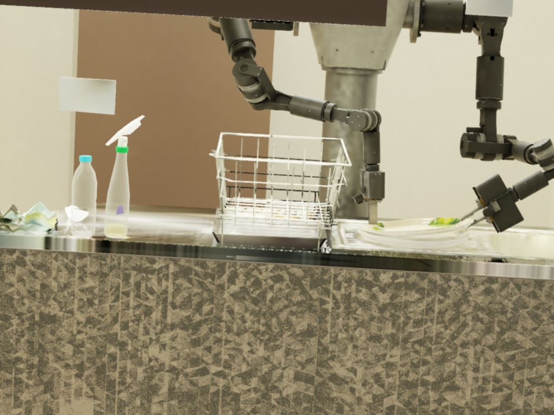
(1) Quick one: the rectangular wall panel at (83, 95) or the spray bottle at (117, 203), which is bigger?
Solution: The spray bottle, by longest dimension.
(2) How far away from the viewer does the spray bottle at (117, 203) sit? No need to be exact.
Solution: Looks like 4.0 meters.
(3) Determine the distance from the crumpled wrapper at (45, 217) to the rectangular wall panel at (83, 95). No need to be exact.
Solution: Straight line: 0.3 meters.
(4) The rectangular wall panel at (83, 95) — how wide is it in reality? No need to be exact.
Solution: Roughly 0.1 meters.
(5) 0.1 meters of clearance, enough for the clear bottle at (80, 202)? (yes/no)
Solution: Yes.
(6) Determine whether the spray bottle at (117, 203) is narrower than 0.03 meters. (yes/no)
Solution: No.
